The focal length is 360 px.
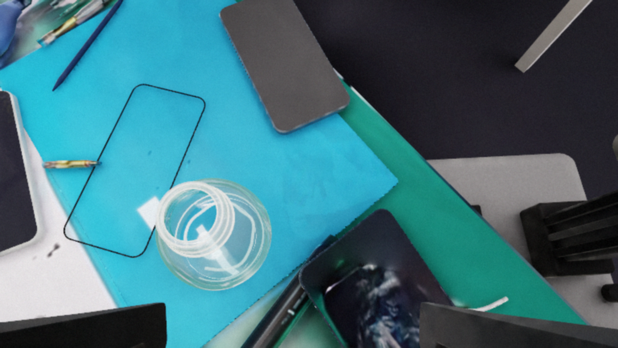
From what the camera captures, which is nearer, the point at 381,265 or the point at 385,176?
the point at 381,265

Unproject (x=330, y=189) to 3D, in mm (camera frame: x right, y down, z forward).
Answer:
(18, 13, 302)

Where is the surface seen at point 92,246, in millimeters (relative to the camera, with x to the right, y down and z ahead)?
(-173, 58, 288)

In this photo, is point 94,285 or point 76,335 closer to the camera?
point 76,335

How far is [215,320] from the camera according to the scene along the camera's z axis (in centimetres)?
26.9

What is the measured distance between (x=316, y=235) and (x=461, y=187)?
72.5cm

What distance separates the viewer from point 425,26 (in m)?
1.331

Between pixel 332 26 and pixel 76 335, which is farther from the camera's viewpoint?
pixel 332 26

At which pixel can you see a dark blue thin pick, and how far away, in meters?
[101,26], 0.355 meters

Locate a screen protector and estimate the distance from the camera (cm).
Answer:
[124,171], 30.7 cm

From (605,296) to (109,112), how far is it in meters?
1.023

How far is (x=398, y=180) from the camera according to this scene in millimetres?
307

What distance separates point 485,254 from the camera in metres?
0.286

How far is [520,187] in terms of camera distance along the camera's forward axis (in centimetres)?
90.7

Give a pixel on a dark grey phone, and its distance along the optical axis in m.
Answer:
[286, 92], 0.324 m

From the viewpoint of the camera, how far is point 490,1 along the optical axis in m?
1.367

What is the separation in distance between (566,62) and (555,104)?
18.4 cm

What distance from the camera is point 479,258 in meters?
0.285

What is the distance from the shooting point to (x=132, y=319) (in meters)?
0.095

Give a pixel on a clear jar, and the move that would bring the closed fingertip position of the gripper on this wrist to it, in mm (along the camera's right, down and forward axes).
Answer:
[196, 240], offset (-58, -11, 87)

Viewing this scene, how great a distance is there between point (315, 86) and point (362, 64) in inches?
40.00
